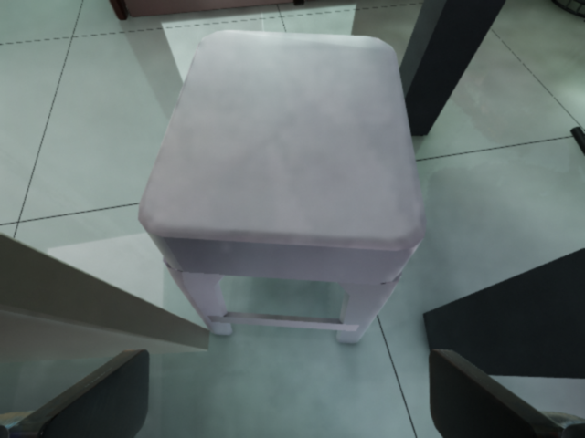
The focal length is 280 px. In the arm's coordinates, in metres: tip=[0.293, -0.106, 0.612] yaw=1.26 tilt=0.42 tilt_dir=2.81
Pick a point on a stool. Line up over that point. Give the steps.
Stool: pixel (284, 145)
Where the gripper would land: (289, 366)
Gap right in the image ≈ -0.005 m
Gap up in the image ≈ 0.191 m
Image right, in the arm's axes = (cos(yaw), sin(yaw)) = (cos(1.26), sin(1.26)) = (0.306, 0.952)
Image up, in the arm's axes = (-sin(yaw), cos(yaw)) = (-0.952, 0.306)
Move = gap right · image right + gap up · image up = -0.005 · (0.306, 0.952) + 0.191 · (-0.952, 0.306) = (-0.183, 0.054) m
New position = tip + move = (0.293, -0.106) + (-0.183, 0.054) = (0.110, -0.052) m
Length of the move = √((-0.183)² + 0.054²) = 0.191 m
Lined up to begin with (within 0.02 m)? 0.191 ≥ 0.02, so no
